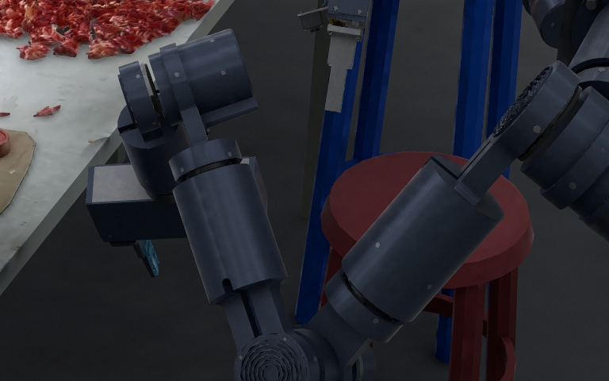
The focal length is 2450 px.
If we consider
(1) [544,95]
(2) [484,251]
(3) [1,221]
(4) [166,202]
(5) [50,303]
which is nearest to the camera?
(1) [544,95]

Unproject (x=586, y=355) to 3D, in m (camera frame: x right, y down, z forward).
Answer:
(0.445, 0.259, 3.870)

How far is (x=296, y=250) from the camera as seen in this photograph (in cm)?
405.5

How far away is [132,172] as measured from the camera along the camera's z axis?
230.7cm

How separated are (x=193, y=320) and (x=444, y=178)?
6.005 feet

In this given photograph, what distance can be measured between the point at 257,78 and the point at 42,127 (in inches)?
66.25

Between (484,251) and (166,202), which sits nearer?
(166,202)

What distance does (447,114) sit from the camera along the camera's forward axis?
4439 mm

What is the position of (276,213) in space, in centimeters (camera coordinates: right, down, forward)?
(-4.7, 3.8, 414.1)

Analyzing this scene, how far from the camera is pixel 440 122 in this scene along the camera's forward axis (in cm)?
441.5

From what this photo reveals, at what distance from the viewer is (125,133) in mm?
2204

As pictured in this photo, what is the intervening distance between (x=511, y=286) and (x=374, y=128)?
488 millimetres

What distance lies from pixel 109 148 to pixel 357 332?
0.76 m

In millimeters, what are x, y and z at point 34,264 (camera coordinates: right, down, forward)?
(-437, 120, 3972)

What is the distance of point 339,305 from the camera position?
212.1 cm

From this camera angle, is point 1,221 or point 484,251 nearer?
point 1,221

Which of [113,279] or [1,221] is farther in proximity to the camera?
[113,279]

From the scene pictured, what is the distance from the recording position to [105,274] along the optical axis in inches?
156.03

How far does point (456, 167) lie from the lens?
2133 millimetres

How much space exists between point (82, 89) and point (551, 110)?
39.01 inches

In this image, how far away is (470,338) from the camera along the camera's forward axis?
336.1 cm

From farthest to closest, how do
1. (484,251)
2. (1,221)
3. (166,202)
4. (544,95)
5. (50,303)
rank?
(50,303)
(484,251)
(1,221)
(166,202)
(544,95)

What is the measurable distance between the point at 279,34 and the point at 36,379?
113.7 cm
